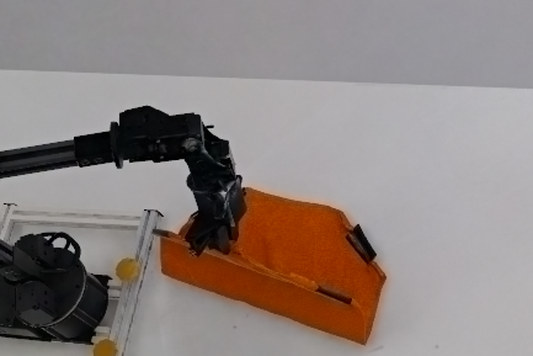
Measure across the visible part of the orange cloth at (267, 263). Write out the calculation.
True size ≈ 14.7 cm
Endpoints: (252, 306), (290, 199)
Apparent size = √((290 − 252)² + (306 − 199)²) = 114 px
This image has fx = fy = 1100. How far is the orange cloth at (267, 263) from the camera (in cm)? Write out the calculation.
Depth = focal length × true size ÷ apparent size = 1100 × 14.7 ÷ 114 = 141.8 cm
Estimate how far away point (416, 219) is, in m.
1.346
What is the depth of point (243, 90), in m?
1.519
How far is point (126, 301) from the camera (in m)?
1.383
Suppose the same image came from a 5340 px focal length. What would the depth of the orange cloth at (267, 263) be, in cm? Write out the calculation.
Depth = focal length × true size ÷ apparent size = 5340 × 14.7 ÷ 114 = 688.6 cm
